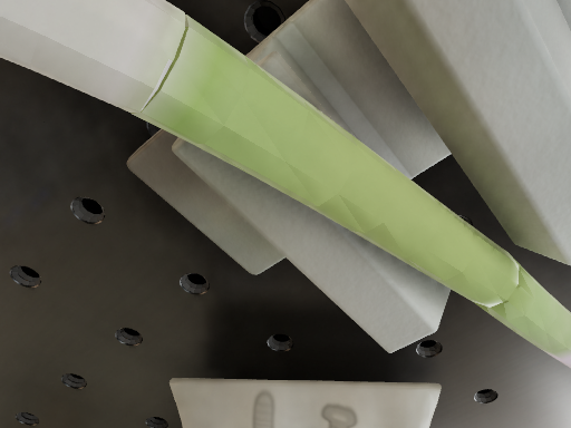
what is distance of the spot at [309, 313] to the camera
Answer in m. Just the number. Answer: 0.098
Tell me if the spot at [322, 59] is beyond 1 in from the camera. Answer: Yes.
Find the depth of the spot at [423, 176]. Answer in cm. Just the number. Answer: 7.5
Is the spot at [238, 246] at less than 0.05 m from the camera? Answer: No.
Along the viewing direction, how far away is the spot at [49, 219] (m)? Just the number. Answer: 0.092
